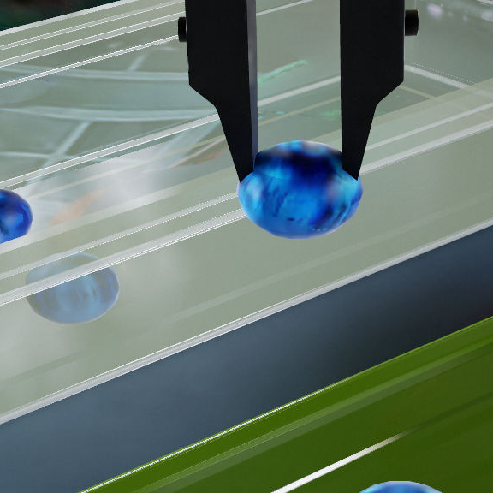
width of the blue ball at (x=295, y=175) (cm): 2.7
